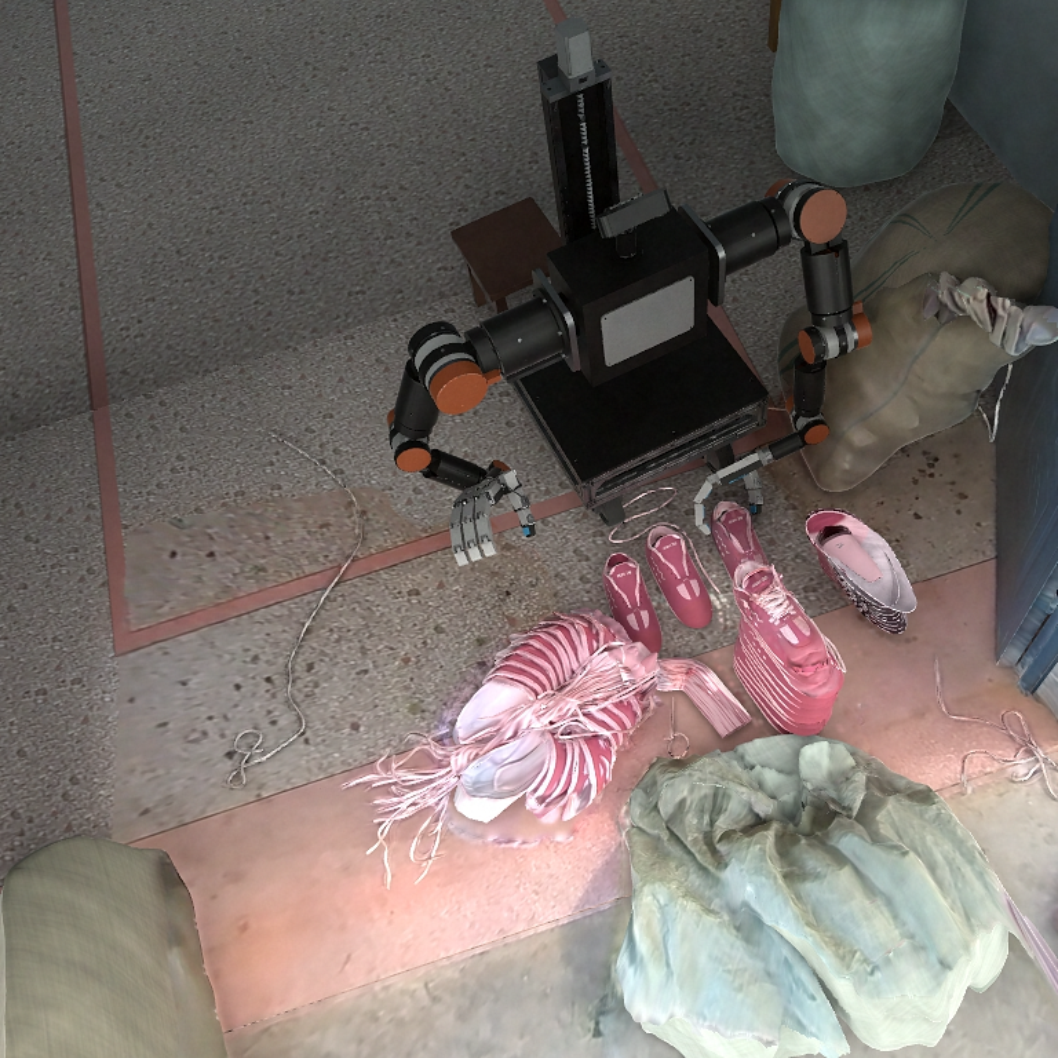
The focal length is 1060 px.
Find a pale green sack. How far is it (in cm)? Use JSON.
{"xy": [830, 914], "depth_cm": 210.2}
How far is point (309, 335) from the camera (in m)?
3.394
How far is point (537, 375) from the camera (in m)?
2.725
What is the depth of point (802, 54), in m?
3.067
